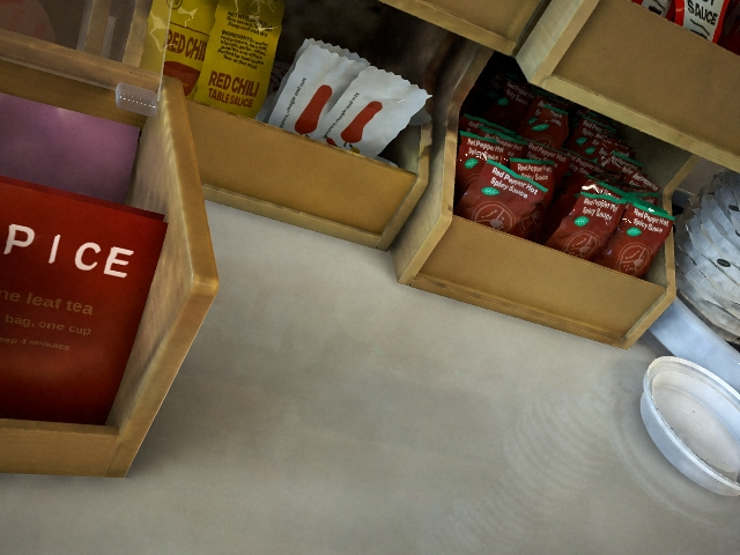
### How far into the scene is the white lid at [707, 406], counting from the camera?
51 centimetres.

### How far into the scene is the white sachet at [392, 104], counting from the camera?
41 centimetres.

### How far into the scene is the red sachet at [589, 212], counting from the camera?
46 centimetres.

### How far into the scene is point [338, 221], counting from the camera?
45 centimetres.

### How far into the scene is point [400, 141], counting from the camera?
47 centimetres.

### How far into the scene is point [712, 359], counting from the camera?
51 centimetres.

### Compute the depth of point [442, 275] in camera coordinates.
46 centimetres.

### Tell me which of point [424, 15] and point [583, 310] is more distant from the lens.
Point [583, 310].

